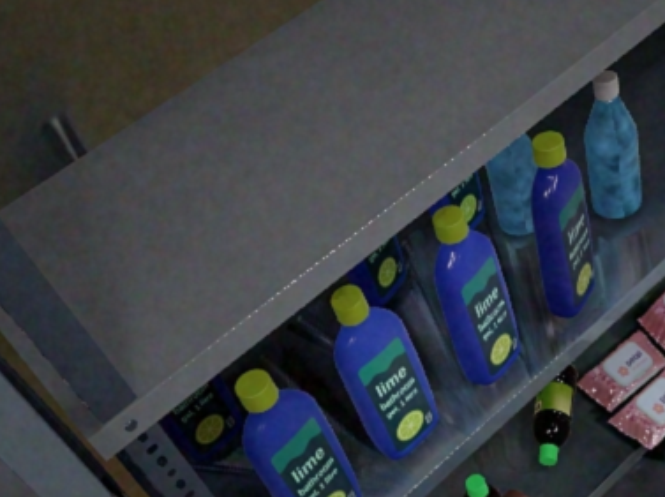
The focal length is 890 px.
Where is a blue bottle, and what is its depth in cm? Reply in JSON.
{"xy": [376, 376], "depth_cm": 99.7}
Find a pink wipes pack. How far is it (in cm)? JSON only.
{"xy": [664, 407], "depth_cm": 149.7}
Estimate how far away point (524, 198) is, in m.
1.273
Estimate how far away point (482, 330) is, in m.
1.081
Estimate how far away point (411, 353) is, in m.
1.031
